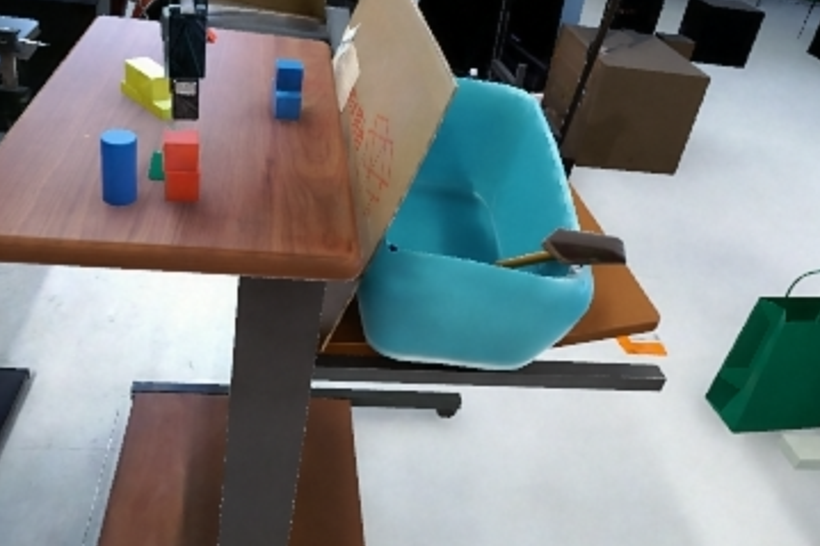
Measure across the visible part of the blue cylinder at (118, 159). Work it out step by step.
True span: about 6.5 cm
Opposite edges: (118, 130), (118, 205)
Apparent span = 205 - 130 = 75 px
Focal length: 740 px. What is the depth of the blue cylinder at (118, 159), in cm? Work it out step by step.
Distance = focal length * true span / apparent span = 740 * 6.5 / 75 = 64.1 cm
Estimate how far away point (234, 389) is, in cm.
74.2
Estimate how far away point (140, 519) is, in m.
1.150
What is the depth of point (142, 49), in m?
0.993
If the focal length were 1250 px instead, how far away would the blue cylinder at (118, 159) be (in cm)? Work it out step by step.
Distance = focal length * true span / apparent span = 1250 * 6.5 / 75 = 108.3 cm
